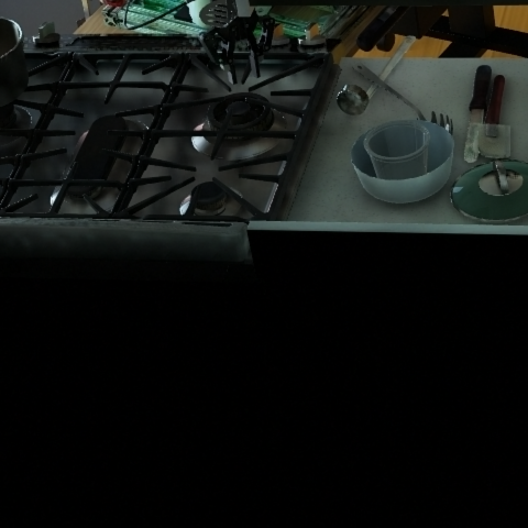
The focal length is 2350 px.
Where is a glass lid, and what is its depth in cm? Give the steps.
Position in the image: (481, 197)
Endpoints: (501, 159), (501, 223)
Span in the image = 223 - 159 = 64 px
Real span ≈ 11.1 cm
Depth = focal length * real span / span in the image = 2350 * 11.1 / 64 = 407.6 cm
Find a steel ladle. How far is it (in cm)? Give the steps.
Position in the image: (347, 101)
Endpoints: (341, 88), (369, 103)
Span in the image = sqrt((369 - 341)^2 + (103 - 88)^2) = 32 px
Real span ≈ 5.6 cm
Depth = focal length * real span / span in the image = 2350 * 5.6 / 32 = 411.2 cm
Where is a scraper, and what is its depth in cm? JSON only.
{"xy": [491, 140], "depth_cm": 406.9}
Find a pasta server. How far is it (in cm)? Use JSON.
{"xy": [375, 80], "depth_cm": 425.5}
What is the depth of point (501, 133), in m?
4.08
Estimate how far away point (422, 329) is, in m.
3.87
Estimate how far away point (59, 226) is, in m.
3.90
